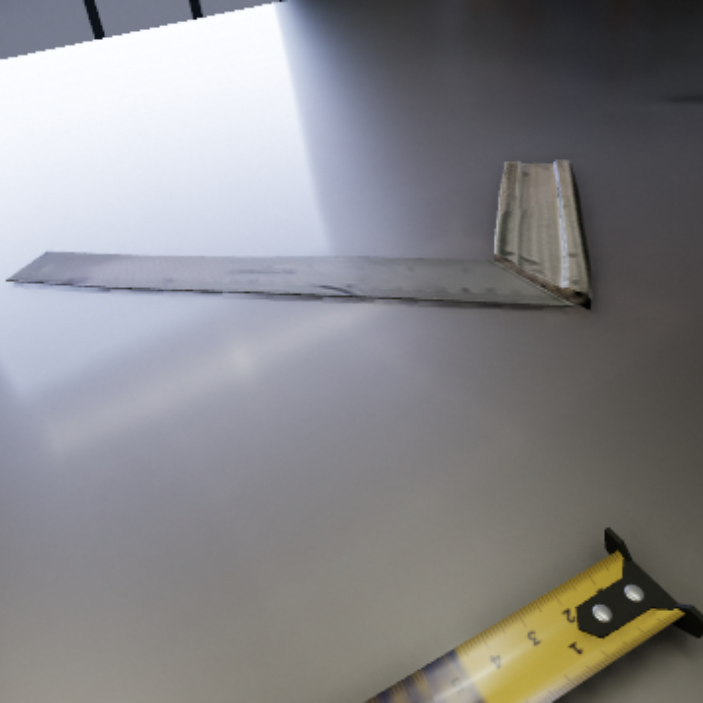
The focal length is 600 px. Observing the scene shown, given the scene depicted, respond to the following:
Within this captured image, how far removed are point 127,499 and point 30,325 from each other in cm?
14.0

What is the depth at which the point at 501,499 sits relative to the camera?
180 mm

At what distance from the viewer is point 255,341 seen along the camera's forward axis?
0.25 metres

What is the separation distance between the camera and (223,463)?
200 mm

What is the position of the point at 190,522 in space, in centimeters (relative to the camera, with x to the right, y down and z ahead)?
(-4.9, 5.0, 18.3)

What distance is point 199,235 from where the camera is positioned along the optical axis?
349mm

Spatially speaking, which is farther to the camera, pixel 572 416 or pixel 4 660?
pixel 572 416

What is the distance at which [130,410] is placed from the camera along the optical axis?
226 millimetres

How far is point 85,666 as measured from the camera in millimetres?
152

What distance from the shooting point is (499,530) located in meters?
0.17

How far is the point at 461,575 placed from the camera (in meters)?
0.16

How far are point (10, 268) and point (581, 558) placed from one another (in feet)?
1.09

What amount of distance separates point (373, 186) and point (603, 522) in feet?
0.87

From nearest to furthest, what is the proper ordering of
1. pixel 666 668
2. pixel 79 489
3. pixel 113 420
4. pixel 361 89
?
pixel 666 668
pixel 79 489
pixel 113 420
pixel 361 89

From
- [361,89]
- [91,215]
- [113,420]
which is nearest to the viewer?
[113,420]

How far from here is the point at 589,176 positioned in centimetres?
35.5

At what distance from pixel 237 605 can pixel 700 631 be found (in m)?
0.10

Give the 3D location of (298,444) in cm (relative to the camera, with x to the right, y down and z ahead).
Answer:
(-1.9, 3.0, 20.4)

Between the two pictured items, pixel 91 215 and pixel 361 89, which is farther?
pixel 361 89

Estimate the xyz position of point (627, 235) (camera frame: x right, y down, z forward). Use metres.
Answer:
(0.132, -0.057, 0.294)

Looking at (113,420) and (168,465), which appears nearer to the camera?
(168,465)

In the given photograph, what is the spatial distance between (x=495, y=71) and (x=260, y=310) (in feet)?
1.49

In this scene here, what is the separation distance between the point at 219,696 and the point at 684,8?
903mm
